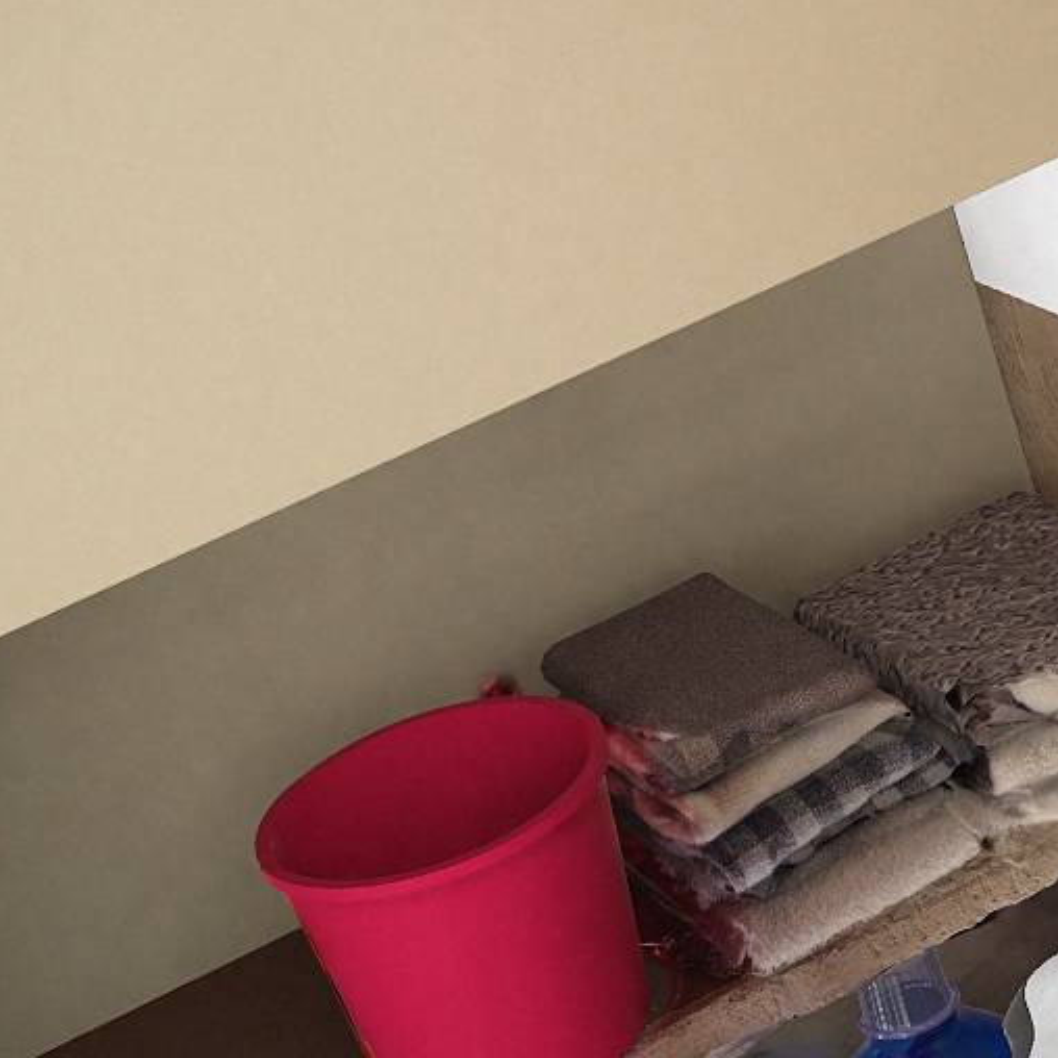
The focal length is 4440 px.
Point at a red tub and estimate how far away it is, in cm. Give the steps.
Location: (519, 892)
Edges: (298, 919), (624, 865)
Size in pixels = sqrt((624 - 298)^2 + (919 - 865)^2) = 330 px
Real size ≈ 18.6 cm
Depth = focal length * real size / size in pixels = 4440 * 18.6 / 330 = 250.3 cm
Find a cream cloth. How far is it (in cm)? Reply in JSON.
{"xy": [792, 752], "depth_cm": 257.7}
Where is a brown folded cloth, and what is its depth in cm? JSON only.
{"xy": [765, 673], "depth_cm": 262.0}
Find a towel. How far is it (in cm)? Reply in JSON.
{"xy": [938, 638], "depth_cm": 271.1}
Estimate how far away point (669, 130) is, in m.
2.435
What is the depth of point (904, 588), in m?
2.787
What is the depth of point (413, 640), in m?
2.796
